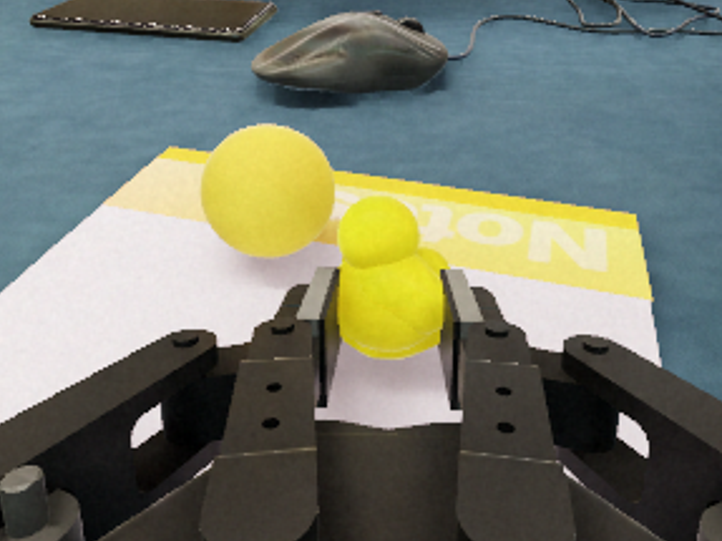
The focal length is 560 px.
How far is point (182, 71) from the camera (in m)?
0.349
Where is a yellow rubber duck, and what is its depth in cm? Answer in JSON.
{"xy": [388, 310], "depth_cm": 14.3}
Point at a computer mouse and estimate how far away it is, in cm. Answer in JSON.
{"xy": [416, 54], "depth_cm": 31.0}
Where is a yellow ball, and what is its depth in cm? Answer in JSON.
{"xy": [275, 169], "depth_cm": 17.1}
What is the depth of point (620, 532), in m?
0.066
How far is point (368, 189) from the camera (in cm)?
23.3
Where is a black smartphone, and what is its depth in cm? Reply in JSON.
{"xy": [227, 21], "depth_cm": 39.9}
